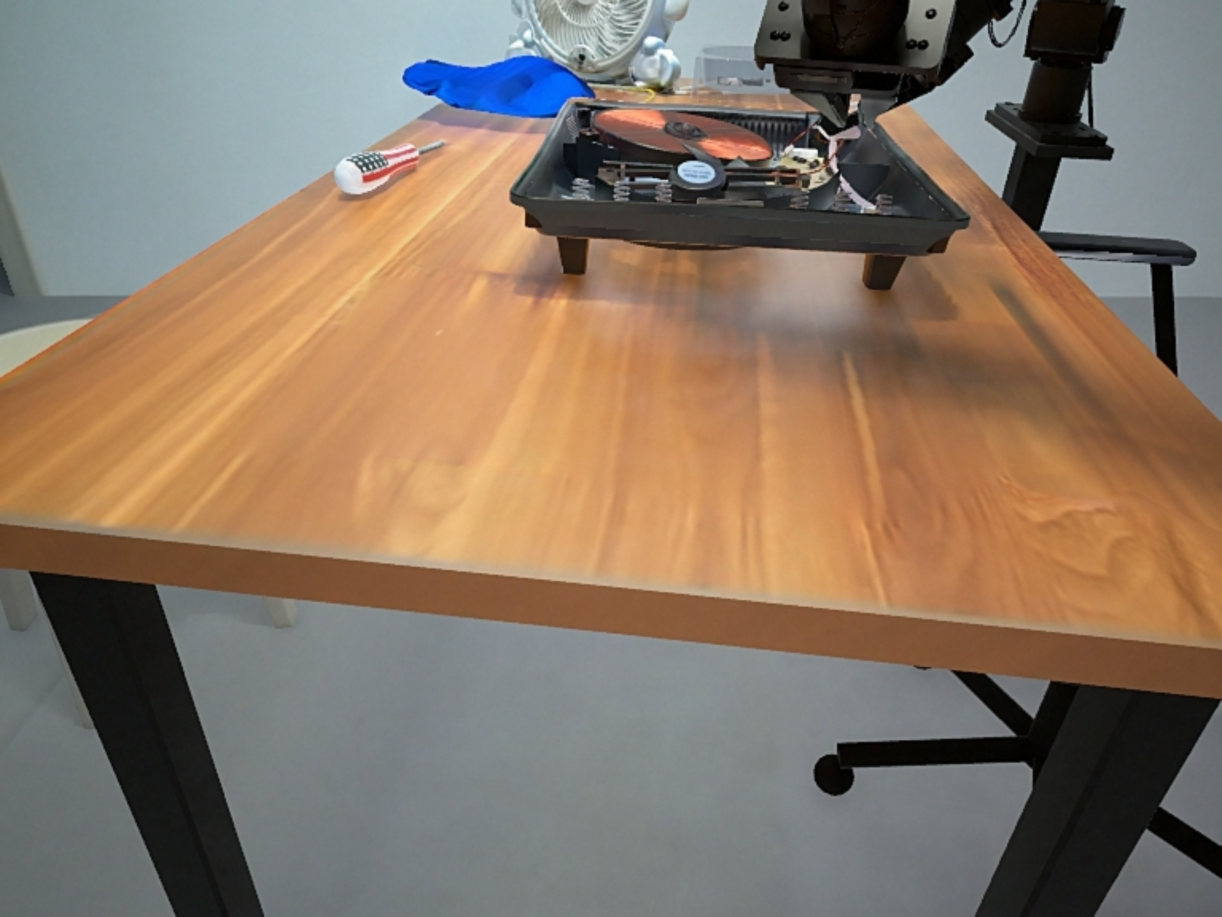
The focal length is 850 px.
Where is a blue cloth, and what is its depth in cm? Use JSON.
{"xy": [502, 89], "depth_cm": 94.6}
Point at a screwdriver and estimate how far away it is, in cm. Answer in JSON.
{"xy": [366, 172], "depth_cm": 68.7}
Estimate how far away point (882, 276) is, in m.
0.546
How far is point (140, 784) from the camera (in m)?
0.458
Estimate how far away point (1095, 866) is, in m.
0.396
